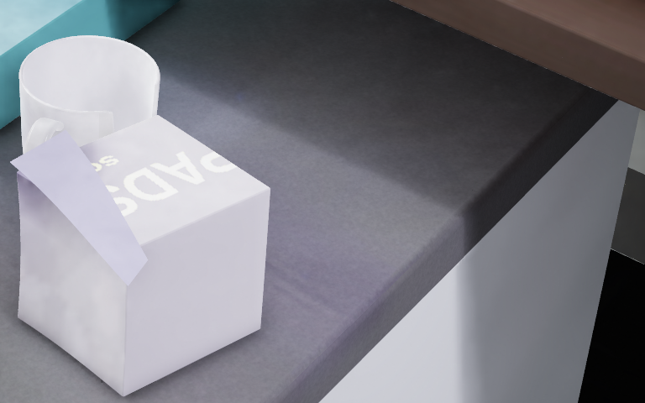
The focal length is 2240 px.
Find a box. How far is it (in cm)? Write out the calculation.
Location: (114, 278)
Edge pixels: (137, 123), (150, 383)
Apparent size = sqrt((150 - 137)**2 + (383 - 123)**2) = 260 px
Physical size ~ 12.9 cm
Depth = focal length * physical size / apparent size = 2240 * 12.9 / 260 = 111.1 cm
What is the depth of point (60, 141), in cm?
109.9
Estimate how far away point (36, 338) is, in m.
1.125
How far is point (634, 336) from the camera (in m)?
2.079
